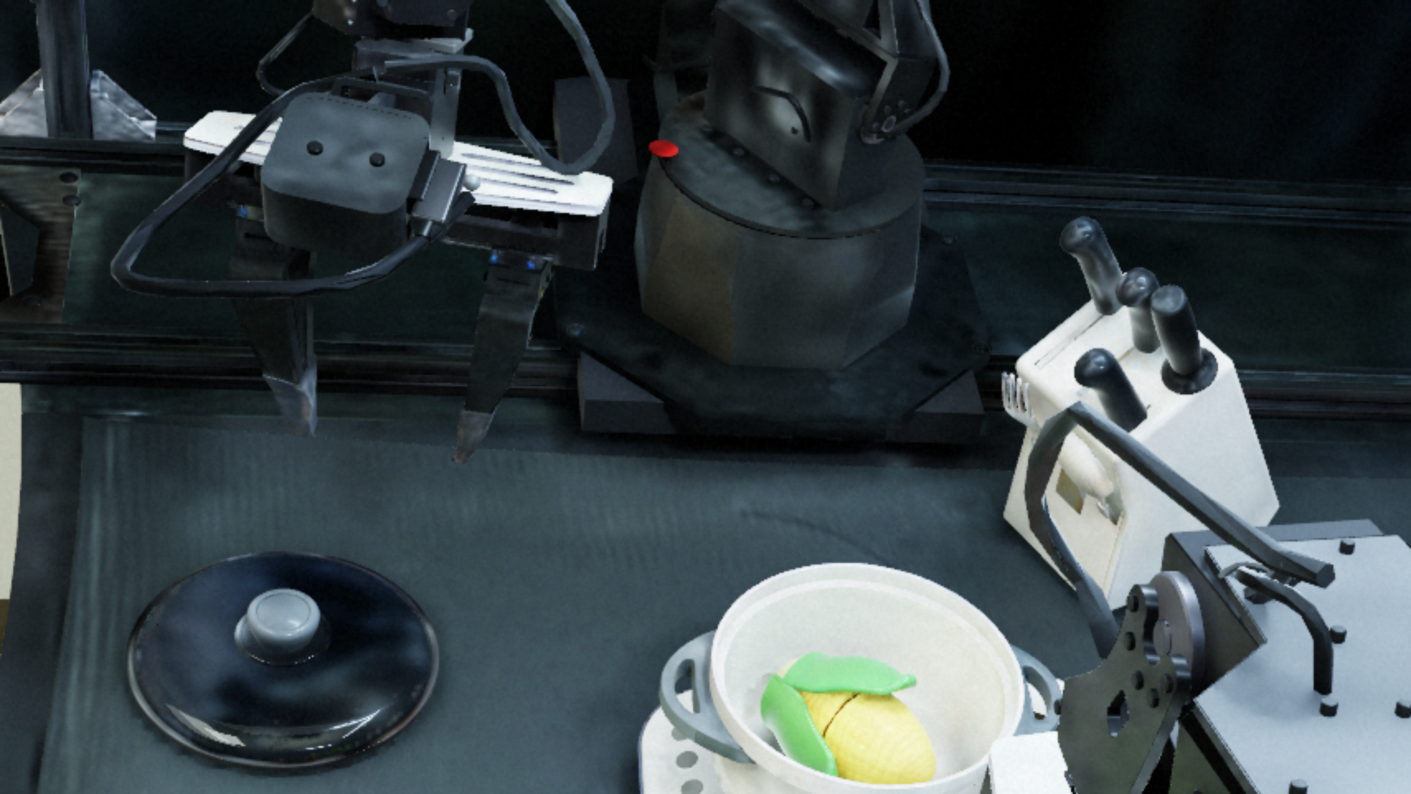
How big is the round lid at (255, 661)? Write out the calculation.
Physical span: about 12.1 cm
Edges: (125, 661), (438, 661)
Span in pixels = 438 - 125 = 313 px
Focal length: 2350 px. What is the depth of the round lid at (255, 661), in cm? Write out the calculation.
Distance from the camera = focal length * physical span / span in pixels = 2350 * 12.1 / 313 = 90.8 cm
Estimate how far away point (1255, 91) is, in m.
1.251
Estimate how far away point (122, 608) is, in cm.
94.9
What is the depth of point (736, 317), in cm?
105.2
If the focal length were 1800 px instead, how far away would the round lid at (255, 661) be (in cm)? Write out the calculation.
Distance from the camera = focal length * physical span / span in pixels = 1800 * 12.1 / 313 = 69.6 cm
